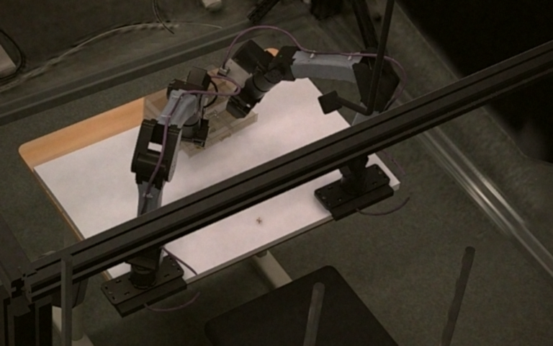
Pixel 142,101 closer than 1000 cm to the lens? Answer yes or no. -> yes
Pixel 275,189 closer than 420 cm to the lens? Answer yes or no. -> yes
Pixel 261,162 closer than 270 cm to the lens? Answer yes or no. -> no
